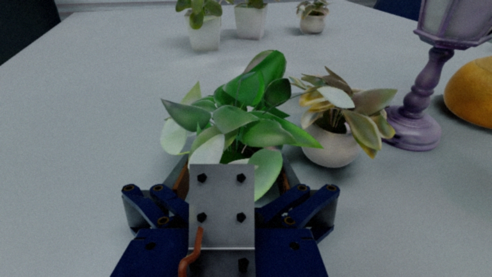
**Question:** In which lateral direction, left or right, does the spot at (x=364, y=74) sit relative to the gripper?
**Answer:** right

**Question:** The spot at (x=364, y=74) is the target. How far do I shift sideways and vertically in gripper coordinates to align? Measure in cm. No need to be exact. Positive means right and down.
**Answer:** 21, -5

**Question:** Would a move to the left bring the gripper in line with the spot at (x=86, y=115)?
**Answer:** yes

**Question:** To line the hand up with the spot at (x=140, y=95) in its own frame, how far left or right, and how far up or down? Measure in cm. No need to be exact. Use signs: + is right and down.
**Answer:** -14, -3

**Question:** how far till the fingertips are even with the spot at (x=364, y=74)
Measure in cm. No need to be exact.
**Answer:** 22

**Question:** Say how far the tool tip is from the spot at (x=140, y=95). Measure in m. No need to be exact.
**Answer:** 0.21

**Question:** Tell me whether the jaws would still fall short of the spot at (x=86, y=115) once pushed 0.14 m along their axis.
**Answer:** no

